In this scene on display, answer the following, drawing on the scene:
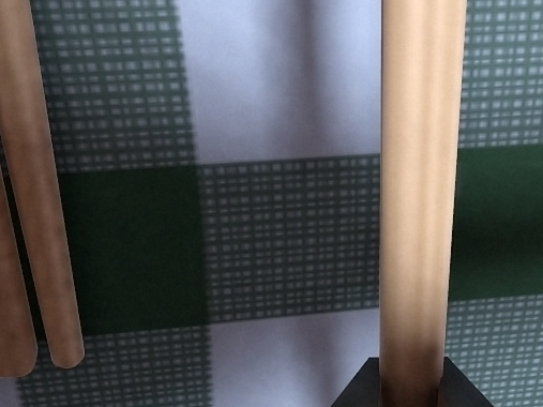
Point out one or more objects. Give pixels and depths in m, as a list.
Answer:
- wooden chopstick (409, 349): 0.081 m

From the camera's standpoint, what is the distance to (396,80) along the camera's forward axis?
0.213 ft

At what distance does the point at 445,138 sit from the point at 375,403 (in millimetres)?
28

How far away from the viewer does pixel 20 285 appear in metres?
0.12

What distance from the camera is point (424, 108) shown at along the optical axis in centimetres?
6.6

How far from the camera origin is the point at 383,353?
8.3cm

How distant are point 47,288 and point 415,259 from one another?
2.35 inches

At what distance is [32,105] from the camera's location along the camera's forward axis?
0.341ft

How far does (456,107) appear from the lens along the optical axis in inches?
2.61

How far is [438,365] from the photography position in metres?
0.08

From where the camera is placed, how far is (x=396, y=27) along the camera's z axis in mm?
62

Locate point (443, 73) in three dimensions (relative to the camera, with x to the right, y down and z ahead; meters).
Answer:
(0.013, -0.010, 0.064)

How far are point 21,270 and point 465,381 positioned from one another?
0.06 meters

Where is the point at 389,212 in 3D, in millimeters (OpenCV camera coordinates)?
(10, 1, 73)
